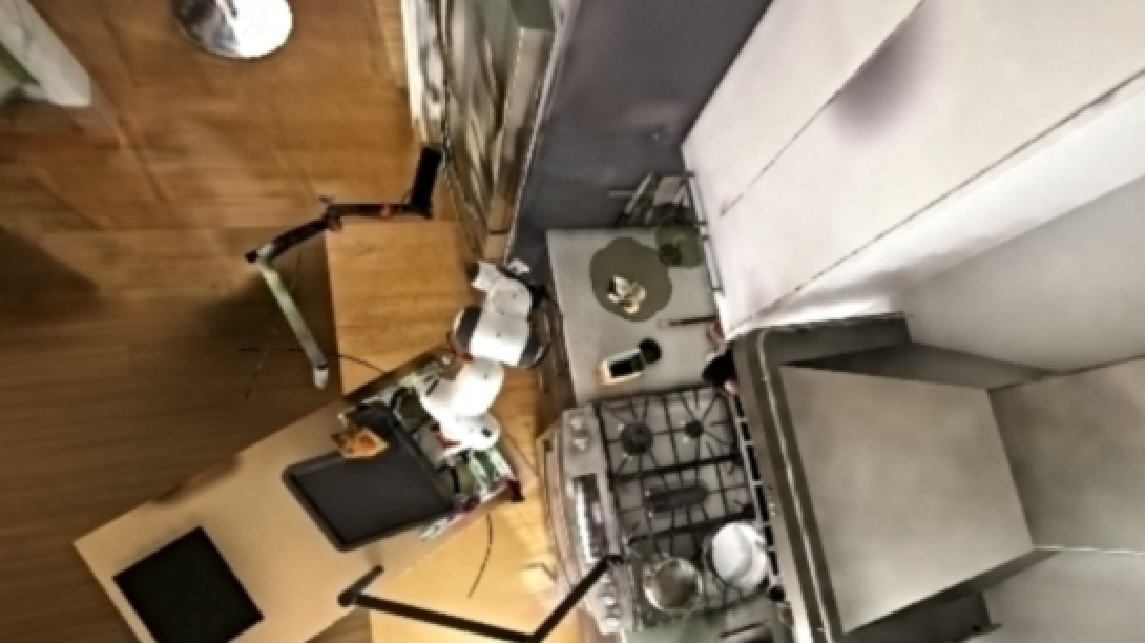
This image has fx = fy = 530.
1. What is the true 3D distance from the cabinet door at <977, 93> to the green dish at <604, 272>?
Estimated: 4.1 feet.
2. width of the green dish at <604, 272>?
1.0 feet
3. I want to know how far the green dish at <604, 272> is from the camera.
It's roughly 6.2 feet from the lens.
4. Find the depth of the cabinet door at <977, 93>.
I'd say 2.6 feet.
